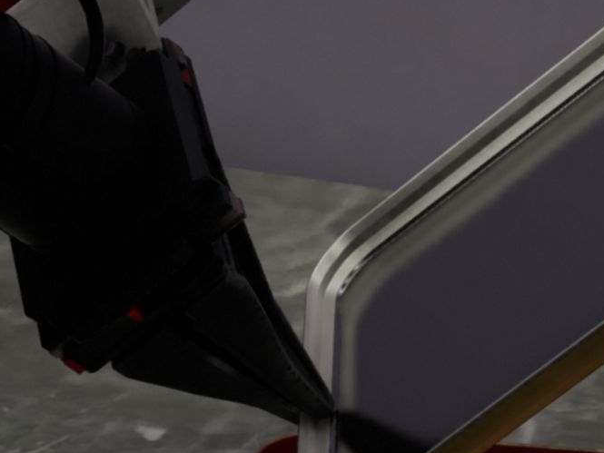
Input: Give me the range from the camera to the square tin lid seen at <483, 274>.
1: 3082 millimetres
2: 1782 millimetres
3: 1030 millimetres
Output: 3
Input: depth of the spot at <373, 178>
1: 2738 millimetres
2: 1492 millimetres
Output: 2
Input: From where this photo was taken, how far away is the spot at <325, 372>?
1: 1997 millimetres
2: 1059 millimetres
3: 562 millimetres
Output: 2
Input: In this photo, does the spot at <111, 4> lie less than 2000 millimetres from the point the shot was taken from?
1: No
2: Yes
Output: 2
